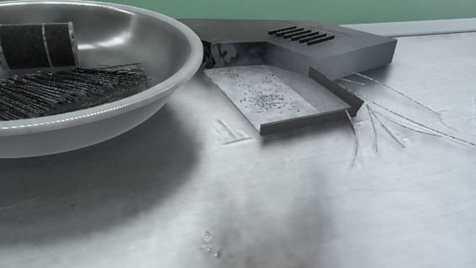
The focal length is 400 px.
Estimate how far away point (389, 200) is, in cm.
20.3
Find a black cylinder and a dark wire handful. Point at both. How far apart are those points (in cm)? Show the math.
Black cylinder: at (35, 46), depth ≈ 26.8 cm
Dark wire handful: at (41, 80), depth ≈ 26.1 cm
Difference across the image ≈ 2.7 cm
Depth difference = 26.8 − 26.1 = 0.7 cm
Straight-line distance = √(difference across the image² + depth difference²) = √(2.7² + 0.7²) = 2.8 cm
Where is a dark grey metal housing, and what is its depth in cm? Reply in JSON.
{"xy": [327, 53], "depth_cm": 30.4}
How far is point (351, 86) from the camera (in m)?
0.312
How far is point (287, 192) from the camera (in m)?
0.202
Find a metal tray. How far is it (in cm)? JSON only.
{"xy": [301, 103], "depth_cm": 27.7}
